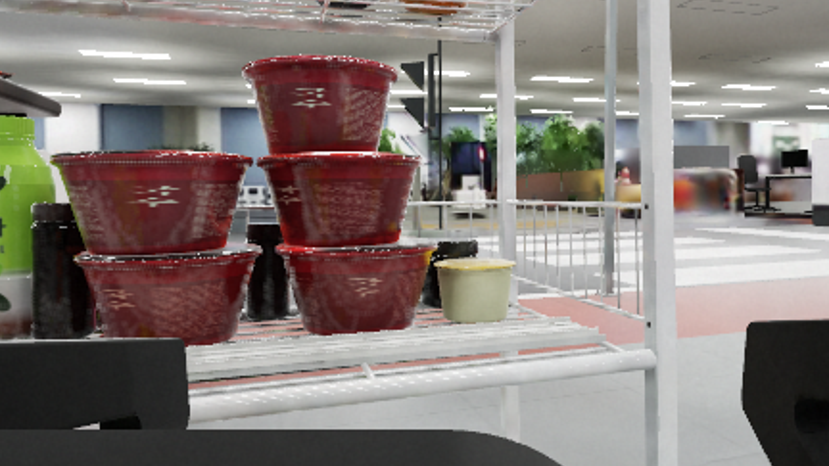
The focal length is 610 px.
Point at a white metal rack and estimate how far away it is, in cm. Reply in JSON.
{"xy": [473, 334], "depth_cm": 41.5}
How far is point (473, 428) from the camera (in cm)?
123.7
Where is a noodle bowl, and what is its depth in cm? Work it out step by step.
Location: (331, 277)
Endpoints: (292, 290), (423, 284)
Size in pixels = √((423 − 292)² + (290 − 284)²) = 131 px
True size ≈ 9.7 cm
Distance from the camera = focal length × true size / size in pixels = 610 × 9.7 / 131 = 45.2 cm
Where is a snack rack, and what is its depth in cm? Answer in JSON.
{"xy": [649, 0], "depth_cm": 38.2}
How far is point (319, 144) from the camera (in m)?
0.43
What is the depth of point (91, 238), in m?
0.39
